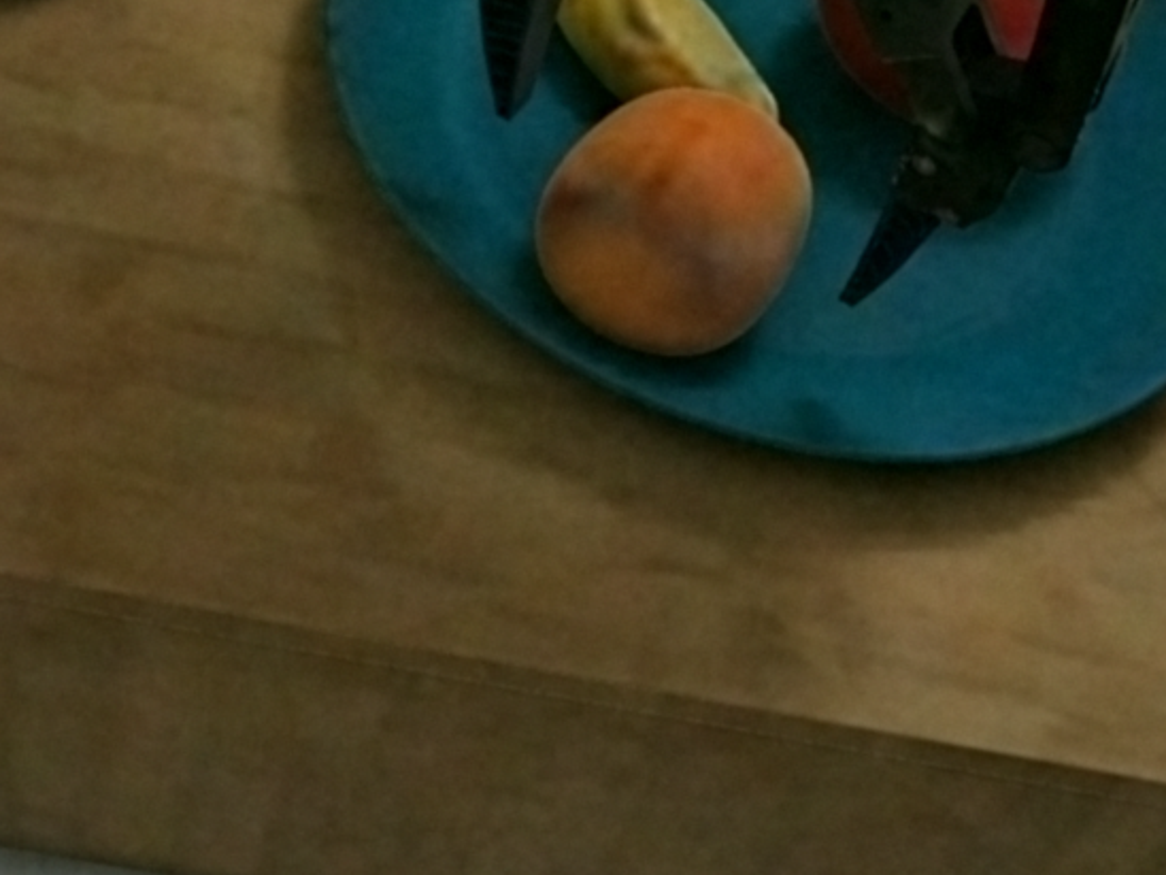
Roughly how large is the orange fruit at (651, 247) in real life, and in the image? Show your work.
Actual size ≈ 6.9 cm
Edge pixels: (580, 319), (776, 122)
Apparent size = √((776 - 580)² + (319 - 122)²) = 278 px
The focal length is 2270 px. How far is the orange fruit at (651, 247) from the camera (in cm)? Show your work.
Distance from the camera = focal length × actual size / apparent size = 2270 × 6.9 / 278 = 56.3 cm
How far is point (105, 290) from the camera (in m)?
0.538
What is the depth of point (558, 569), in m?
0.511
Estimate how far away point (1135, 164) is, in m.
0.618
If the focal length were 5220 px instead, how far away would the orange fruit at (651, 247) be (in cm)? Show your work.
Distance from the camera = focal length × actual size / apparent size = 5220 × 6.9 / 278 = 129.6 cm
